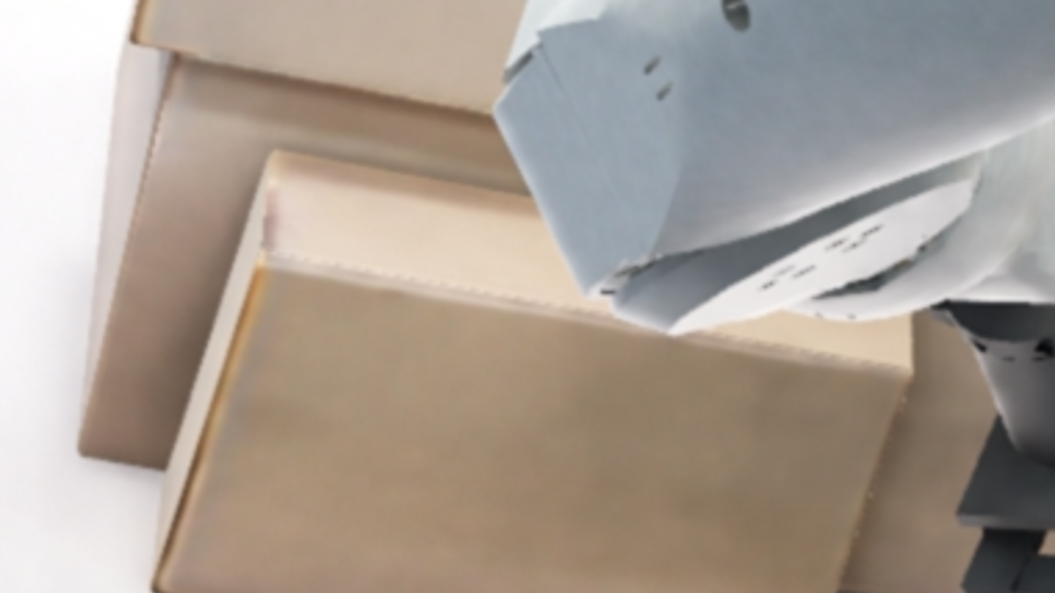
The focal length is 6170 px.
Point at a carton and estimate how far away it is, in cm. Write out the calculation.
Location: (585, 475)
Edge pixels: (199, 369), (870, 496)
Size in pixels = √((870 - 199)² + (496 - 369)²) = 683 px
Actual size ≈ 24.1 cm
Depth = focal length × actual size / size in pixels = 6170 × 24.1 / 683 = 217.7 cm
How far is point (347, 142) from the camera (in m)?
2.152
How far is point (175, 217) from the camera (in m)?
2.168
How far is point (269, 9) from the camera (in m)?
2.114
